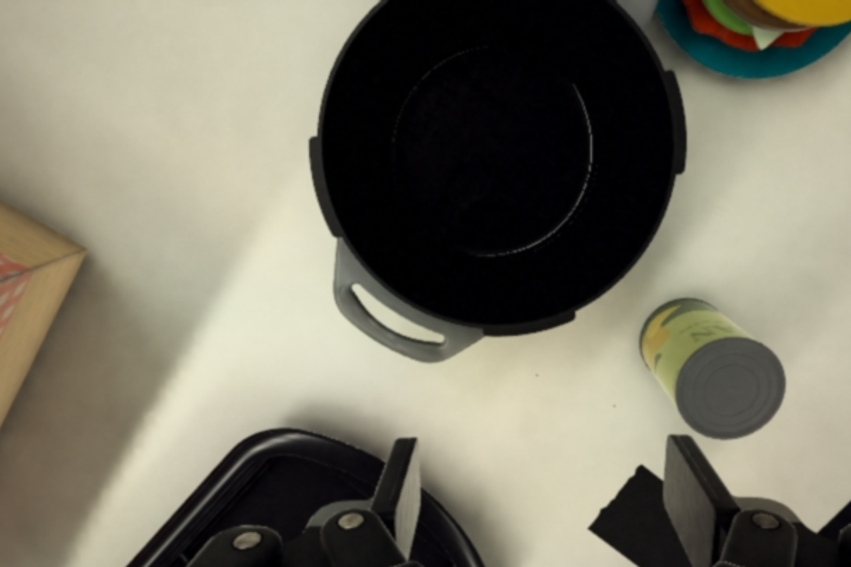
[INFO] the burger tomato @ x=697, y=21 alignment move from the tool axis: right: 68 mm; up: 137 mm
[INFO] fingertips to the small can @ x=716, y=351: 99 mm
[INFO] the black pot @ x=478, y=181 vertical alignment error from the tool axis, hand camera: up: 73 mm
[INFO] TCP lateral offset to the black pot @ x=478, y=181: left: 21 mm
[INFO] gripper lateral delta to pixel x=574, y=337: right: 25 mm
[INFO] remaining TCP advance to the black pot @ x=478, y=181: 118 mm
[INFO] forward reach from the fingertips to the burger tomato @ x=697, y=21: 105 mm
